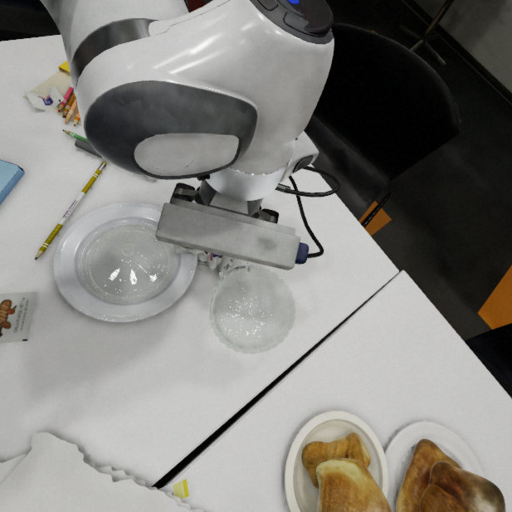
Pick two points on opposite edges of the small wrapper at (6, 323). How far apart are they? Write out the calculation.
Physical size ≈ 6.2 cm
Opposite edges: (2, 342), (13, 293)
Size in the image = √((13 − 2)² + (342 − 293)²) = 50 px
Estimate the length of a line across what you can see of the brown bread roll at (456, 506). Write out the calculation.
Physical size ≈ 10.7 cm
Opposite edges: (419, 506), (505, 506)
Size in the image = 505 − 419 = 86 px
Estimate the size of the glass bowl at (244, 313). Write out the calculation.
Physical size ≈ 12.5 cm
Opposite edges: (252, 265), (252, 354)
Size in the image = 354 − 265 = 89 px
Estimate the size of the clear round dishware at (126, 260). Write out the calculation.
Physical size ≈ 12.0 cm
Opposite edges: (115, 226), (140, 301)
Size in the image = √((140 − 115)² + (301 − 226)²) = 79 px
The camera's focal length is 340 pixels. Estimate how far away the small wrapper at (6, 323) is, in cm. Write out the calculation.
Distance from the camera = focal length × physical size ÷ size in the image = 340 × 6.2 ÷ 50 = 42.2 cm
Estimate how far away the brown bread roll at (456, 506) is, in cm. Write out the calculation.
Distance from the camera = focal length × physical size ÷ size in the image = 340 × 10.7 ÷ 86 = 42.3 cm
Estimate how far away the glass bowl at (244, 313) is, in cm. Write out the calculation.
Distance from the camera = focal length × physical size ÷ size in the image = 340 × 12.5 ÷ 89 = 47.8 cm
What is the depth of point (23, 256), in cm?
46.2
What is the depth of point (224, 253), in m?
0.325
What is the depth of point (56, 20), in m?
0.239
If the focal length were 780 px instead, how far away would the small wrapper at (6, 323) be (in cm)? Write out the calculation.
Distance from the camera = focal length × physical size ÷ size in the image = 780 × 6.2 ÷ 50 = 96.7 cm
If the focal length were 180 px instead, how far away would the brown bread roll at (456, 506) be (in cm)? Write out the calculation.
Distance from the camera = focal length × physical size ÷ size in the image = 180 × 10.7 ÷ 86 = 22.4 cm
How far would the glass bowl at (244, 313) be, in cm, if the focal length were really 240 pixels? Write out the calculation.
Distance from the camera = focal length × physical size ÷ size in the image = 240 × 12.5 ÷ 89 = 33.7 cm
